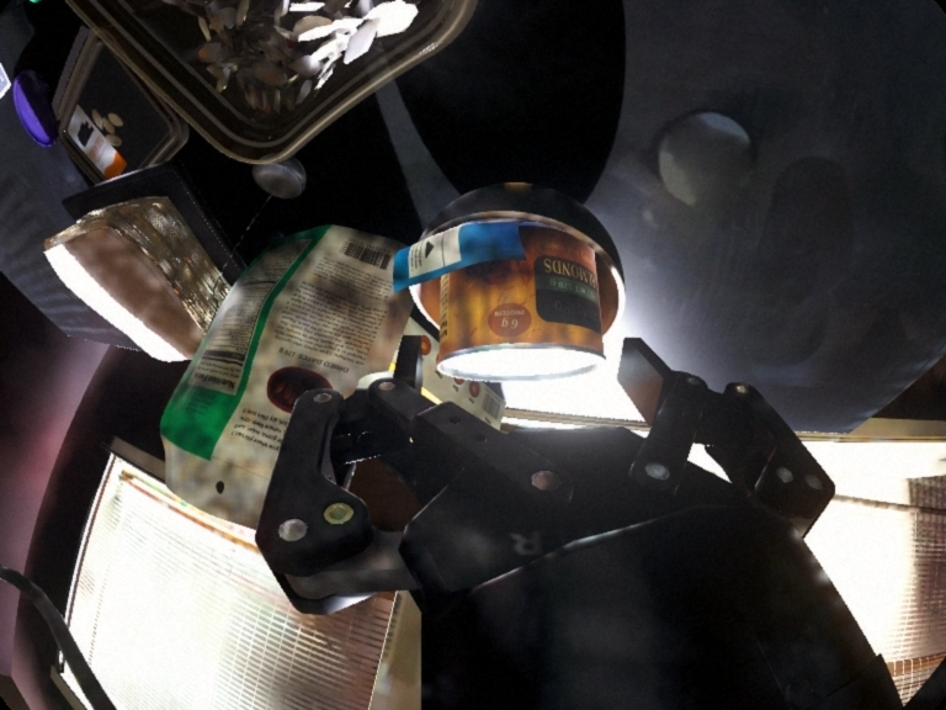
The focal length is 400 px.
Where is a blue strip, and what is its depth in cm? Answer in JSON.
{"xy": [436, 250], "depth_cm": 16.3}
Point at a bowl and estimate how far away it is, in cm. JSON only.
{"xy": [499, 205], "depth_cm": 16.1}
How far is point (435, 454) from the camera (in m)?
0.098
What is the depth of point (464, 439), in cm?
8.8
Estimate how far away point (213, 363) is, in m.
0.215
